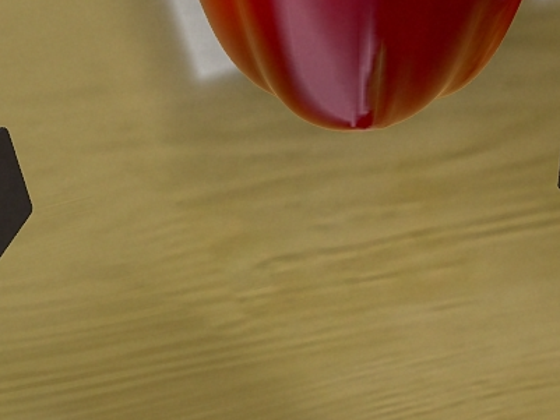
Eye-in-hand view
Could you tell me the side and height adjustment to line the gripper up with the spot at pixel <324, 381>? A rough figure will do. 1 inch to the right / 6 inches down
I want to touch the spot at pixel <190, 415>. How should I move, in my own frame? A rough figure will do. 2 inches to the left / 7 inches down / 3 inches forward
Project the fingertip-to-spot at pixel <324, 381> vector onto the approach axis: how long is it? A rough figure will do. 3 inches
